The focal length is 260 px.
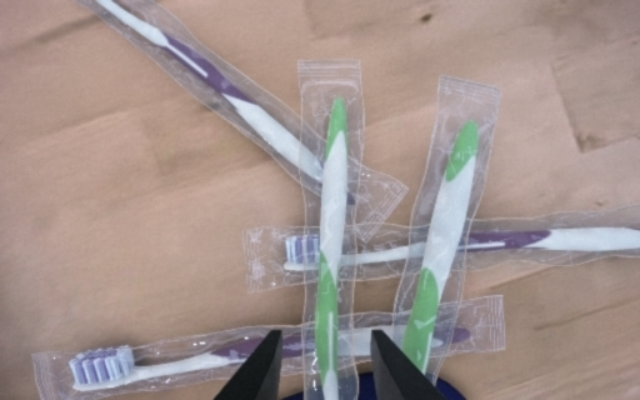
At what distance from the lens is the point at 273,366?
75mm

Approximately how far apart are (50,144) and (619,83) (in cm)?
28.0

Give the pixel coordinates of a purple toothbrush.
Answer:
[230,89]

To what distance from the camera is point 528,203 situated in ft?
0.420

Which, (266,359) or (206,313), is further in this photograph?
(206,313)

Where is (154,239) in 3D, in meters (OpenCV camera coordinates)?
(-0.082, 0.019, 0.130)

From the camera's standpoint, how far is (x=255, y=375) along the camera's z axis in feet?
0.224

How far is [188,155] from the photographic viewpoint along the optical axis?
129mm

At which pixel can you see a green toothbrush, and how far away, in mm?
(331,205), 101 mm

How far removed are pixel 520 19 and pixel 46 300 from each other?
270mm

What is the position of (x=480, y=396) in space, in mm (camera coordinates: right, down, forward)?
(79, 96, 129)

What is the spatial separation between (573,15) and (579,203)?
0.091m

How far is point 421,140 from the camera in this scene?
128mm

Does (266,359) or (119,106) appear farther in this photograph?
(119,106)

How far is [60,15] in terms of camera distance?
0.129 metres

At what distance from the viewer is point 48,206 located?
0.130 m

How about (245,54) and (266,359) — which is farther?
(245,54)

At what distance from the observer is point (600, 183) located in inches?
5.03

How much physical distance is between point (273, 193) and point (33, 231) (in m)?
0.120
